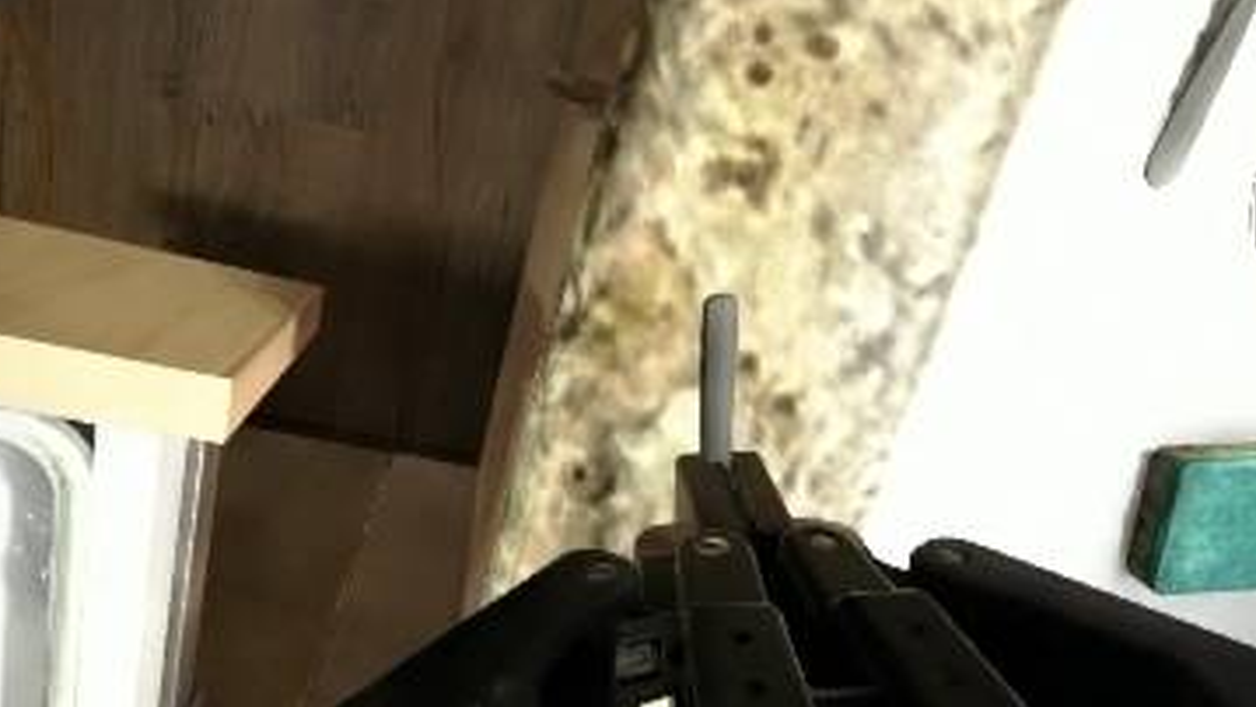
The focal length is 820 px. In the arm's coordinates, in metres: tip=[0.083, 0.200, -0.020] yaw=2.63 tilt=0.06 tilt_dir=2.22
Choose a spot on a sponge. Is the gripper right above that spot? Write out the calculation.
Sponge: at (1201, 502)
Spot straight below the gripper: (685, 447)
Gap right in the image ≈ 0.268 m
Gap up in the image ≈ -0.096 m
Image right, in the arm's axes = (cos(yaw), sin(yaw)) = (cos(2.63), sin(2.63)) = (-0.872, 0.490)
Image up, in the arm's axes = (-sin(yaw), cos(yaw)) = (-0.490, -0.872)
Move = gap right · image right + gap up · image up = 0.268 · (-0.872, 0.490) + (-0.096) · (-0.490, -0.872) = (-0.187, 0.215) m
Goal = tip + move = (0.083, 0.200) + (-0.187, 0.215) = (-0.104, 0.415) m
Length of the move = √((-0.187)² + 0.215²) = 0.285 m
Lined up (within 0.02 m)? 0.285 ≥ 0.02, so no
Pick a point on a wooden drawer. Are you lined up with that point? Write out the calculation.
Wooden drawer: at (162, 337)
Spot straight below the gripper: (685, 447)
Gap right in the image ≈ -0.140 m
Gap up in the image ≈ 0.014 m
Image right, in the arm's axes = (cos(yaw), sin(yaw)) = (cos(2.63), sin(2.63)) = (-0.872, 0.490)
Image up, in the arm's axes = (-sin(yaw), cos(yaw)) = (-0.490, -0.872)
Move = gap right · image right + gap up · image up = -0.140 · (-0.872, 0.490) + 0.014 · (-0.490, -0.872) = (0.115, -0.081) m
Goal = tip + move = (0.083, 0.200) + (0.115, -0.081) = (0.198, 0.119) m
Length of the move = √(0.115² + (-0.081)²) = 0.141 m
Lined up (within 0.02 m)? 0.141 ≥ 0.02, so no
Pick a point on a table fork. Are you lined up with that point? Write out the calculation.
Table fork: at (1201, 89)
Spot straight below the gripper: (685, 447)
Gap right in the image ≈ 0.235 m
Gap up in the image ≈ 0.082 m
Image right, in the arm's axes = (cos(yaw), sin(yaw)) = (cos(2.63), sin(2.63)) = (-0.872, 0.490)
Image up, in the arm's axes = (-sin(yaw), cos(yaw)) = (-0.490, -0.872)
Move = gap right · image right + gap up · image up = 0.235 · (-0.872, 0.490) + 0.082 · (-0.490, -0.872) = (-0.245, 0.044) m
Goal = tip + move = (0.083, 0.200) + (-0.245, 0.044) = (-0.162, 0.244) m
Length of the move = √((-0.245)² + 0.044²) = 0.249 m
Lined up (within 0.02 m)? 0.249 ≥ 0.02, so no
